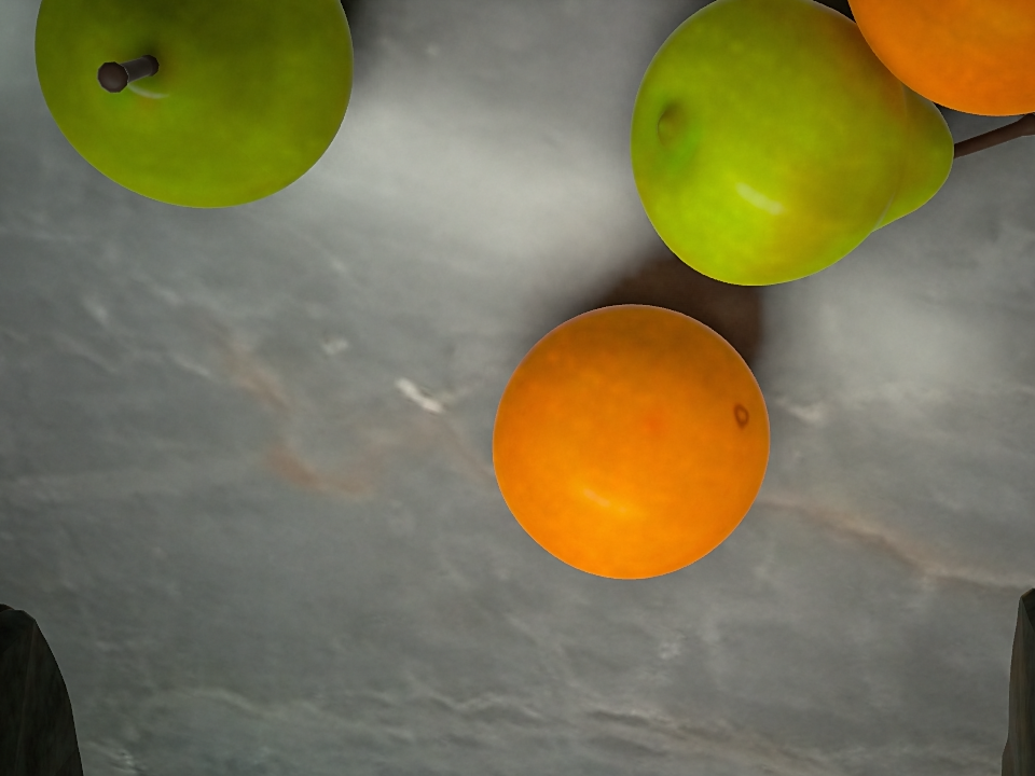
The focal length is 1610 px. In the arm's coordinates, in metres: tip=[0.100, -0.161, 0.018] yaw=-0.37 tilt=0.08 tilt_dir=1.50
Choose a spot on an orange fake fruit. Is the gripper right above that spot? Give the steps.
Orange fake fruit: pixel (598, 447)
Where the gripper would land: (629, 72)
Offset right in the picture ≈ -0.003 m
Offset up in the picture ≈ -0.032 m
Picture right, in the arm's axes = (cos(yaw), sin(yaw)) = (cos(-0.37), sin(-0.37)) = (0.932, -0.362)
Picture up, in the arm's axes = (-sin(yaw), cos(yaw)) = (0.362, 0.932)
Move = offset right × picture right + offset up × picture up = -0.003 × (0.932, -0.362) + (-0.032) × (0.362, 0.932) = (-0.014, -0.029) m
Goal = tip + move = (0.100, -0.161) + (-0.014, -0.029) = (0.086, -0.190) m
Distance to move = √((-0.014)² + (-0.029)²) = 0.032 m
Lined up (within 0.02 m)? 0.032 ≥ 0.02, so no
